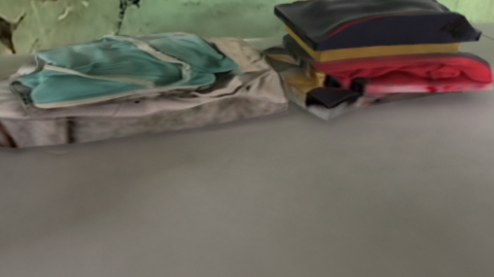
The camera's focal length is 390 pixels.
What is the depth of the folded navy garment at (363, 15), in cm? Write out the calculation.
Physical span ≈ 16.1 cm
Opposite edges: (282, 20), (451, 11)
Apparent span = sqrt((451 - 282)^2 + (20 - 11)^2) = 169 px
Distance from the camera = focal length * physical span / apparent span = 390 * 16.1 / 169 = 37.2 cm
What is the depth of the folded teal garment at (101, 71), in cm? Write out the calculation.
Physical span ≈ 17.2 cm
Opposite edges: (7, 86), (222, 53)
Apparent span = sqrt((222 - 7)^2 + (86 - 53)^2) = 218 px
Distance from the camera = focal length * physical span / apparent span = 390 * 17.2 / 218 = 30.8 cm
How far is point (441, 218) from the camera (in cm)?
21.4
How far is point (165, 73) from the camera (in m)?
0.31
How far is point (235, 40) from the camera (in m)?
0.40
